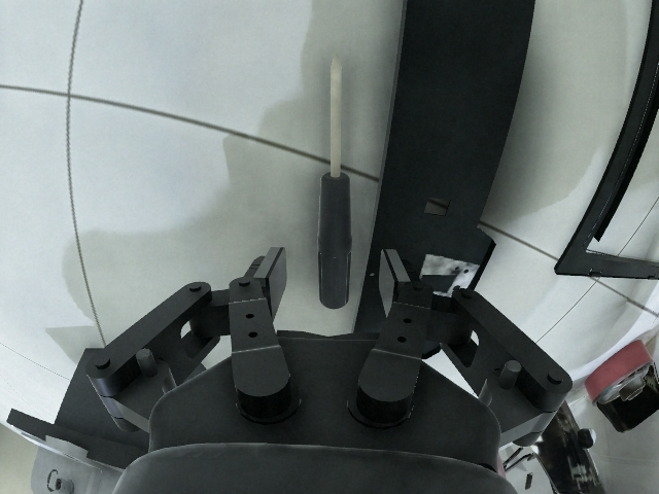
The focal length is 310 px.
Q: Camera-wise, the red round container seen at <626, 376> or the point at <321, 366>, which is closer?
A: point at <321, 366>
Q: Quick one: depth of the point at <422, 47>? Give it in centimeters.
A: 10.7
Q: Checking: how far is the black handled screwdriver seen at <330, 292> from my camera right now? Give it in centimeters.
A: 16.9
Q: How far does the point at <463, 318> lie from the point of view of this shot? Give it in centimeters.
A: 9.8
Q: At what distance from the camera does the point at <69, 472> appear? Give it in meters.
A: 0.137
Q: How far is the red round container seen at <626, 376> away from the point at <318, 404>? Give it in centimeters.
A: 54.0
